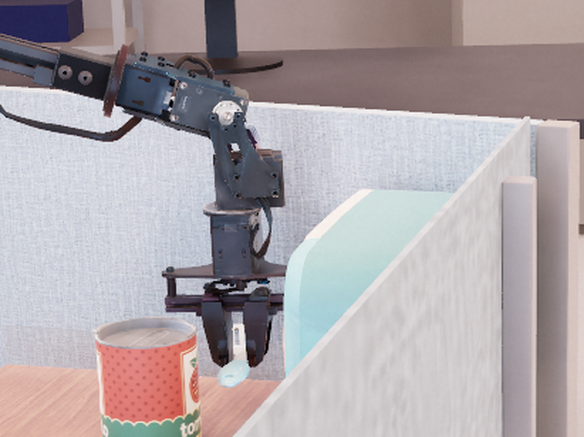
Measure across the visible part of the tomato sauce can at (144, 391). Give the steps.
Actual size: about 6.4 cm
Edges: (99, 395), (198, 387)
Size in the image = sqrt((198 - 99)^2 + (395 - 387)^2) = 99 px
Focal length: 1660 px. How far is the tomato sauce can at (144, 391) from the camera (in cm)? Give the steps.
Depth = focal length * actual size / size in the image = 1660 * 6.4 / 99 = 107.3 cm
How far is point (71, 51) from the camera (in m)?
1.066
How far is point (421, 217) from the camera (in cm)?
106.8
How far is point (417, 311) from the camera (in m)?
0.817
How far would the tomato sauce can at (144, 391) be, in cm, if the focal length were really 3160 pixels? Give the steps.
Depth = focal length * actual size / size in the image = 3160 * 6.4 / 99 = 204.3 cm
